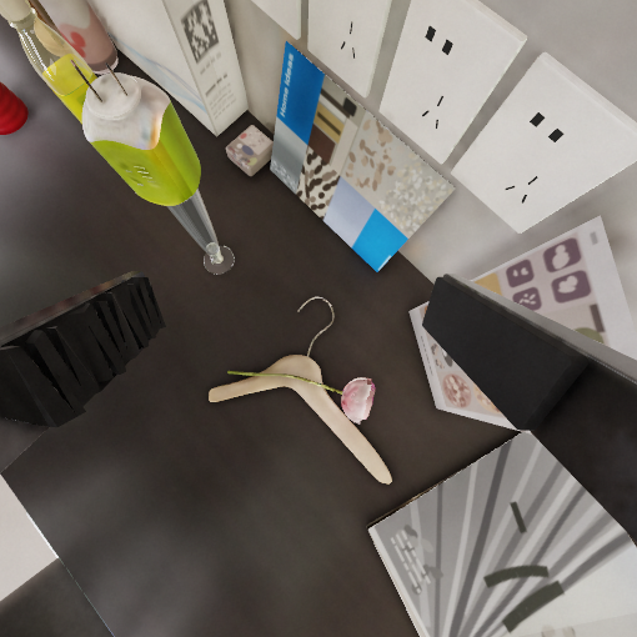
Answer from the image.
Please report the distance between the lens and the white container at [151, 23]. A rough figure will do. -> About 30 centimetres.
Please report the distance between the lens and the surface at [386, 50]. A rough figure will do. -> About 23 centimetres.
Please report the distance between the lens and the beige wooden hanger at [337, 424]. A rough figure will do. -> About 31 centimetres.
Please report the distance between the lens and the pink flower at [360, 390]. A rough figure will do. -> About 28 centimetres.
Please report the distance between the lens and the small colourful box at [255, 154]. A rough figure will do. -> About 38 centimetres.
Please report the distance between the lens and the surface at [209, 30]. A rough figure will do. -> About 31 centimetres.
